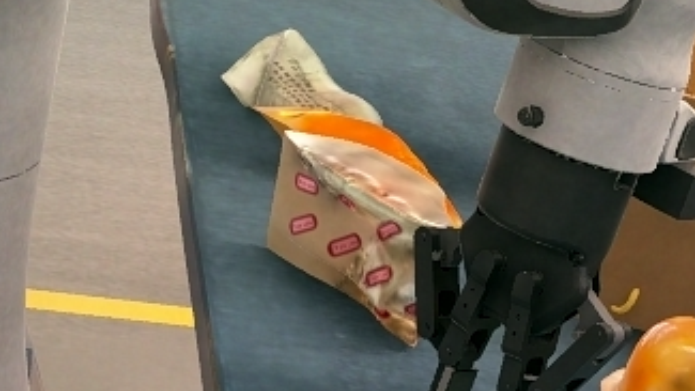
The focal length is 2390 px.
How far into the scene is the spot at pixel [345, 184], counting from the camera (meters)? Around 1.37 m
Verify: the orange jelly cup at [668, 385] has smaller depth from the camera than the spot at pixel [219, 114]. Yes
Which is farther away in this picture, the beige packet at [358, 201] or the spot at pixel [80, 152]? The spot at pixel [80, 152]
